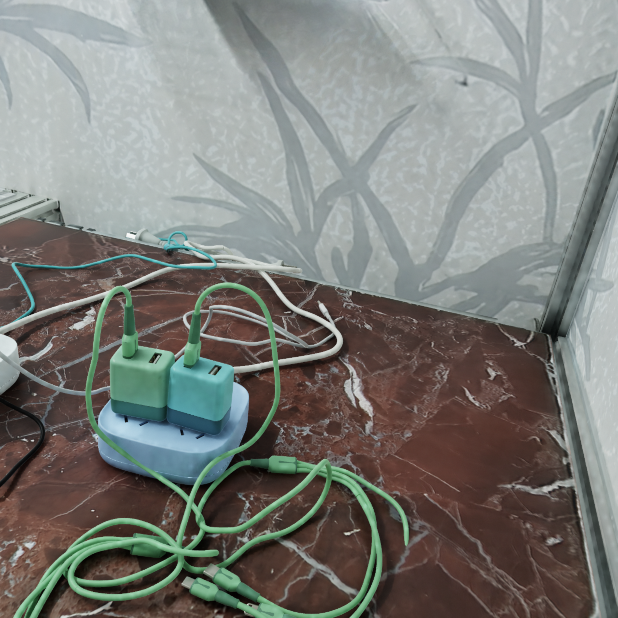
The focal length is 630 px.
Report the depth value at the green plug at (137, 392). [meters] Digits only.
0.438

Report the depth value at the surface at (326, 400). [meters] Digits only.
0.559

Report the depth value at the white power strip cord at (80, 302). [meters] Digits only.
0.650

Report the depth value at the surface at (111, 609). [meters] Digits only.
0.348

Report the depth value at the white usb cable at (233, 341). [meters] Digits only.
0.586

Report the depth value at the surface at (114, 487). [meters] Digits only.
0.431

Relative to the green cables at (228, 584), how far back does the surface at (181, 411) sit (meters)? Digits only.
0.078

